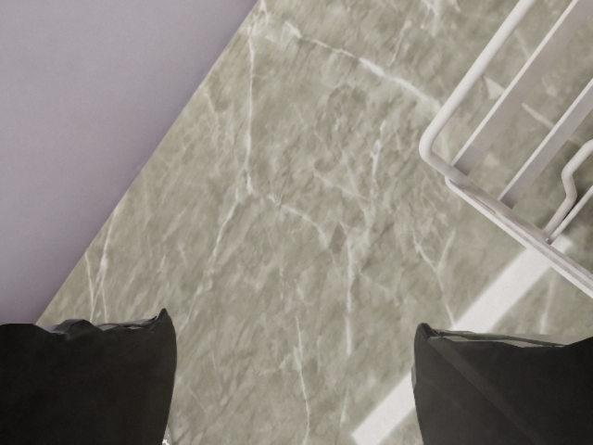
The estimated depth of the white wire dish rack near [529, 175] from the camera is 327 mm.
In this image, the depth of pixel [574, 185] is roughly 349 mm.
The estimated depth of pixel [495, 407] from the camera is 74 mm.
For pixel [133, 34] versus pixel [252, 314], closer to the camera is pixel [252, 314].
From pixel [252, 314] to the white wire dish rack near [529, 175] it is 255 mm.
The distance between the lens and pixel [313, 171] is 506 mm.
